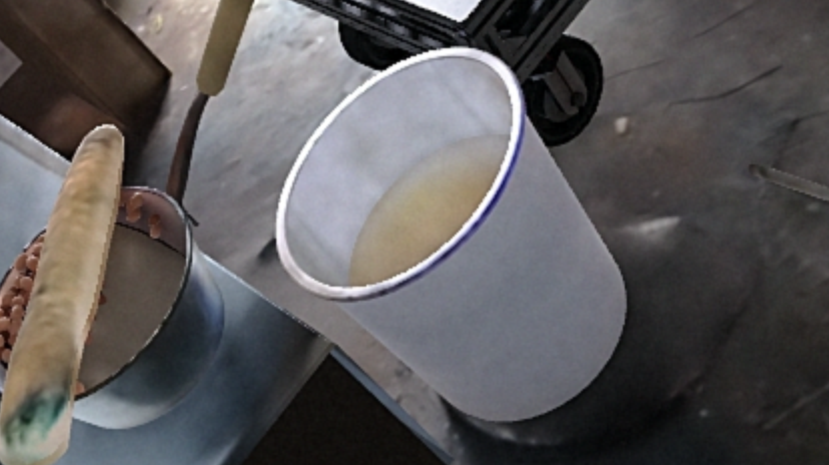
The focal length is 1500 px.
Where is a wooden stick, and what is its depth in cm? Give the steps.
Location: (75, 307)
Edge pixels: (32, 291), (98, 305)
Span in the image = sqrt((98 - 32)**2 + (305 - 291)**2) = 67 px
Actual span ~ 4.4 cm
Distance = focal length * actual span / span in the image = 1500 * 4.4 / 67 = 98.5 cm
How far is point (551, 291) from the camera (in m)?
1.646
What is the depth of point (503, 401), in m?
1.732
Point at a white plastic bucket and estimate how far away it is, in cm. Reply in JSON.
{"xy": [431, 265], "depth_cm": 151.3}
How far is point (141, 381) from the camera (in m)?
0.952
